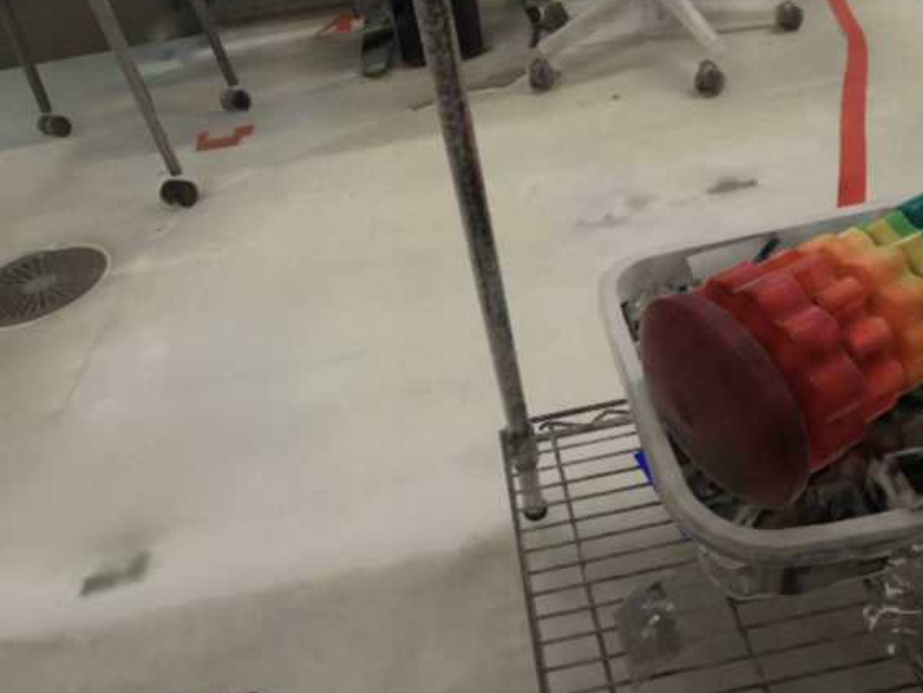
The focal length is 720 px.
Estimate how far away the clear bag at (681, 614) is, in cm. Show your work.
Actual size ≈ 8.7 cm
Edge pixels: (622, 647), (723, 592)
Size in pixels = sqrt((723 - 622)^2 + (647 - 592)^2) = 115 px
Distance = focal length * actual size / size in pixels = 720 * 8.7 / 115 = 54.5 cm
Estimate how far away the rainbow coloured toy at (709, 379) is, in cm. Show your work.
Actual size ≈ 14.7 cm
Edge pixels: (655, 299), (790, 501)
Size in pixels = sqrt((790 - 655)^2 + (501 - 299)^2) = 243 px
Distance = focal length * actual size / size in pixels = 720 * 14.7 / 243 = 43.6 cm
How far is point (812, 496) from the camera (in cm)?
47.4
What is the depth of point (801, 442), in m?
0.402
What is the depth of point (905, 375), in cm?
45.8
